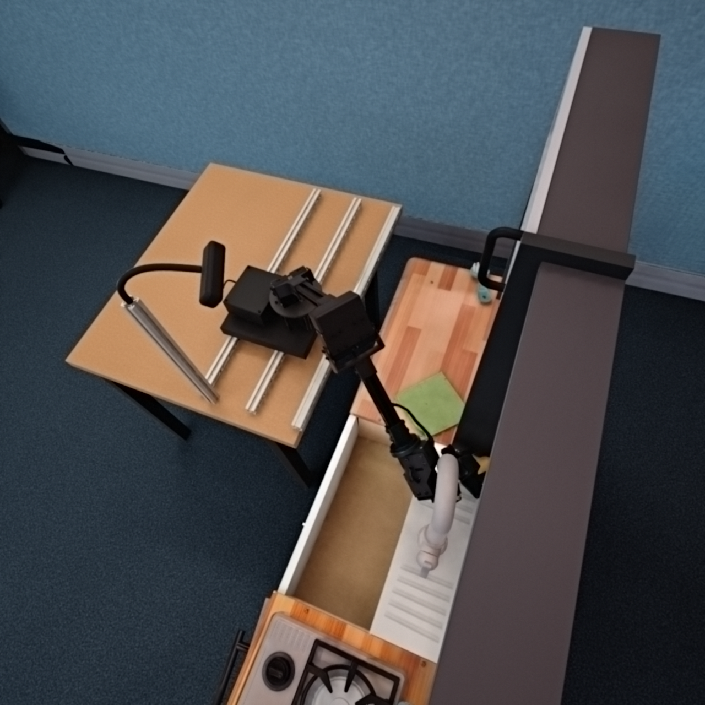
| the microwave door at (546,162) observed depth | 44 cm |
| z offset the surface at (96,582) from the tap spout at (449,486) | 72 cm |
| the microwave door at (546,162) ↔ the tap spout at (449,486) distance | 40 cm |
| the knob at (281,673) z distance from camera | 70 cm |
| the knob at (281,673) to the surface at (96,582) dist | 90 cm |
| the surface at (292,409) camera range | 93 cm |
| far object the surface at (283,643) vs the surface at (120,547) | The surface at (120,547) |
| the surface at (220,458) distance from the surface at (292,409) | 66 cm |
